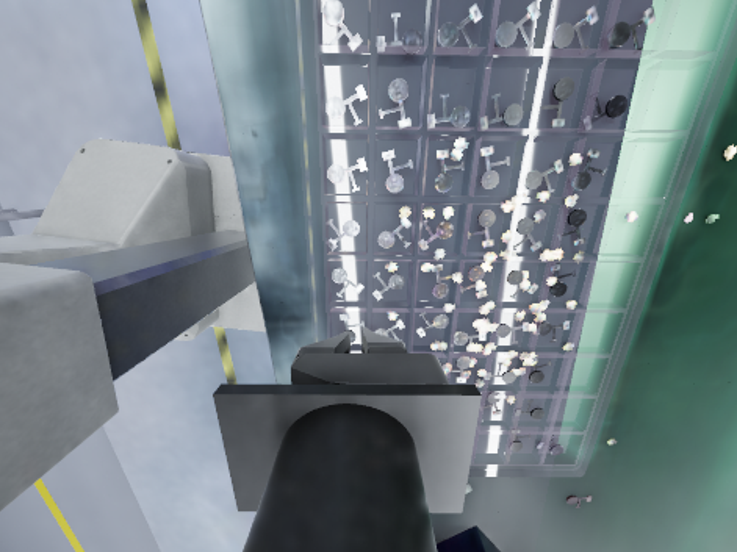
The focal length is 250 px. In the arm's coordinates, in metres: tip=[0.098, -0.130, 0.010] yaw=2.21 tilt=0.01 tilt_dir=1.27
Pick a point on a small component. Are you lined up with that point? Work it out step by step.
Small component: at (509, 28)
Going straight down, the gripper lands at: (356, 329)
Error right in the picture: about 0.095 m
Error up in the picture: about 0.203 m
Picture right, in the arm's axes = (cos(yaw), sin(yaw)) = (cos(2.21), sin(2.21)) = (-0.597, 0.803)
Picture up, in the arm's axes = (-sin(yaw), cos(yaw)) = (-0.803, -0.597)
Move = error right * picture right + error up * picture up = 0.095 * (-0.597, 0.803) + 0.203 * (-0.803, -0.597) = (-0.220, -0.045) m
Goal = tip + move = (0.098, -0.130) + (-0.220, -0.045) = (-0.122, -0.175) m
Distance to move = sqrt((-0.220)^2 + (-0.045)^2) = 0.225 m
Lined up (within 0.02 m)? 0.225 >= 0.02, so no
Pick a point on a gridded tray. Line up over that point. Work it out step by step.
Gridded tray: at (639, 143)
Going straight down, the gripper lands at: (356, 329)
Error right in the picture: about 0.197 m
Error up in the picture: about 0.143 m
Picture right, in the arm's axes = (cos(yaw), sin(yaw)) = (cos(2.21), sin(2.21)) = (-0.597, 0.803)
Picture up, in the arm's axes = (-sin(yaw), cos(yaw)) = (-0.803, -0.597)
Move = error right * picture right + error up * picture up = 0.197 * (-0.597, 0.803) + 0.143 * (-0.803, -0.597) = (-0.232, 0.073) m
Goal = tip + move = (0.098, -0.130) + (-0.232, 0.073) = (-0.134, -0.057) m
Distance to move = sqrt((-0.232)^2 + 0.073^2) = 0.243 m
Lined up before the move (within 0.02 m)? 0.243 >= 0.02, so no
